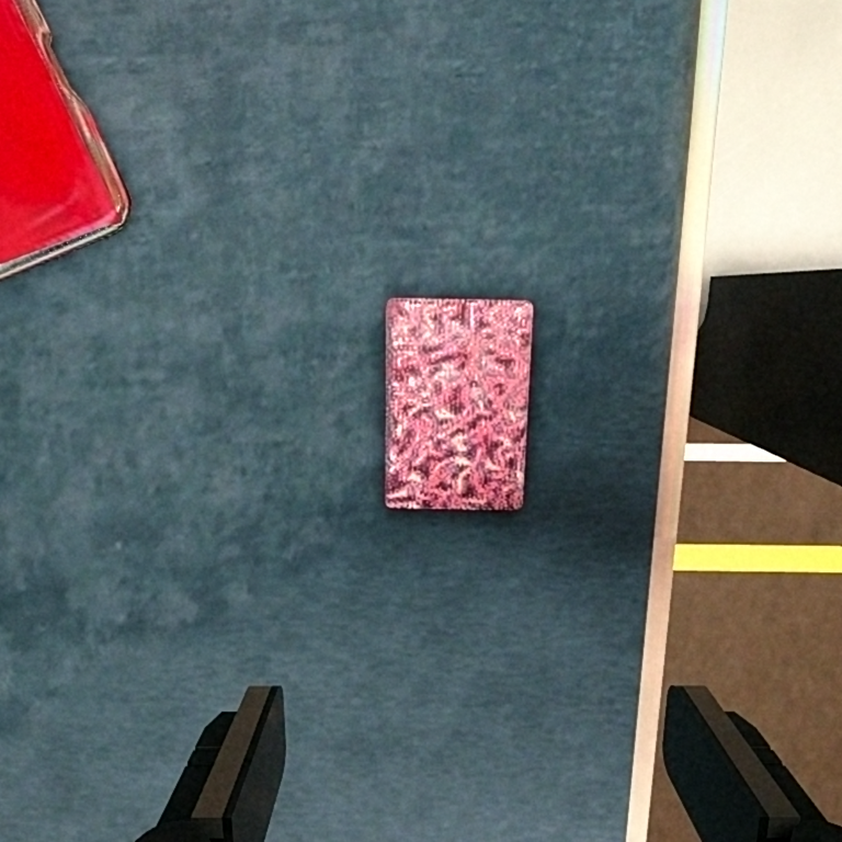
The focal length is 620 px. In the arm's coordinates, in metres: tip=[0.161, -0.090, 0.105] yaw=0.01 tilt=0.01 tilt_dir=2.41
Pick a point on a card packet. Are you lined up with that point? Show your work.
Card packet: at (462, 360)
Spot straight below the gripper: (450, 512)
Error right in the picture ≈ 0.004 m
Error up in the picture ≈ 0.067 m
Picture right, in the arm's axes = (cos(yaw), sin(yaw)) = (cos(0.01), sin(0.01)) = (1.000, 0.010)
Picture up, in the arm's axes = (-sin(yaw), cos(yaw)) = (-0.010, 1.000)
Move = error right · picture right + error up · picture up = 0.004 · (1.000, 0.010) + 0.067 · (-0.010, 1.000) = (0.003, 0.067) m
Goal = tip + move = (0.161, -0.090) + (0.003, 0.067) = (0.164, -0.023) m
Length of the move = √(0.003² + 0.067²) = 0.067 m
Lined up (within 0.02 m)? 0.067 ≥ 0.02, so no
